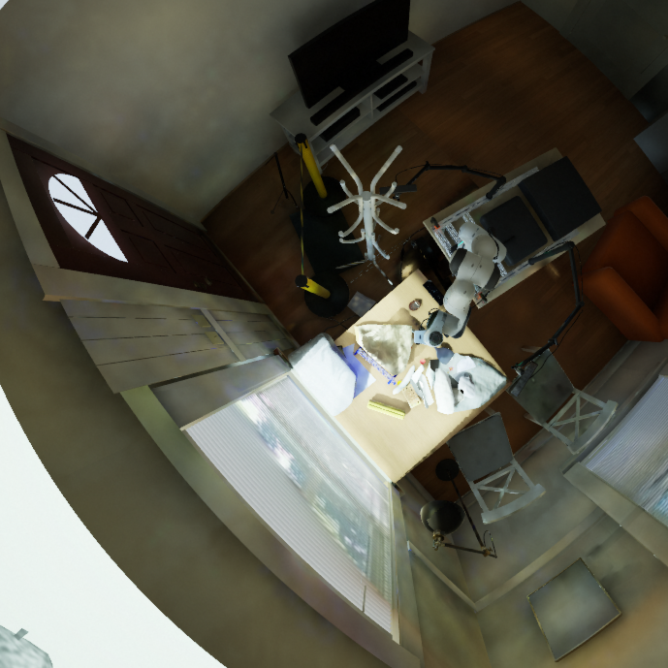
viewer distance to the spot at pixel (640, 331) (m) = 2.13
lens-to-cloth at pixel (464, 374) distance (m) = 2.02
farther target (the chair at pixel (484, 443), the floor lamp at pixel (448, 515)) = chair
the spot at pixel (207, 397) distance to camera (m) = 1.16
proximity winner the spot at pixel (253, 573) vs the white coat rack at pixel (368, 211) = spot at pixel (253, 573)
